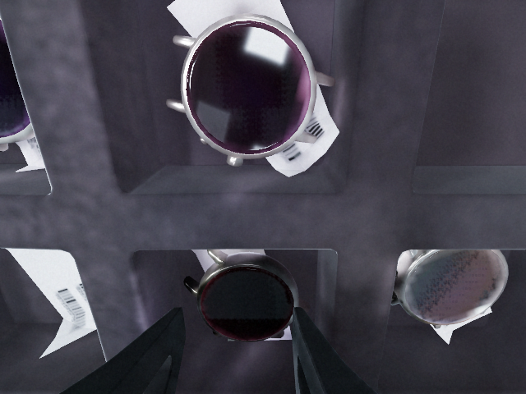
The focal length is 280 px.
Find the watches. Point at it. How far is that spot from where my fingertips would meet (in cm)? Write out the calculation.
Where the fingertips would meet: pixel (238, 320), depth ≈ 9.9 cm
Watches: pixel (257, 86), depth ≈ 7.9 cm
Forward = object depth - fingertip depth = 7.9 - 9.9 = -2.0 cm
Right of the fingertips ≈ 0.7 cm
Down from the fingertips ≈ -7.6 cm
Distance = √(forward² + right² + down²) = √((-2.0)² + 0.7² + (-7.6)²) = 7.9 cm
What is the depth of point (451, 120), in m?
0.095
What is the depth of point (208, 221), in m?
0.075
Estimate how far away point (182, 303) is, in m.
0.121
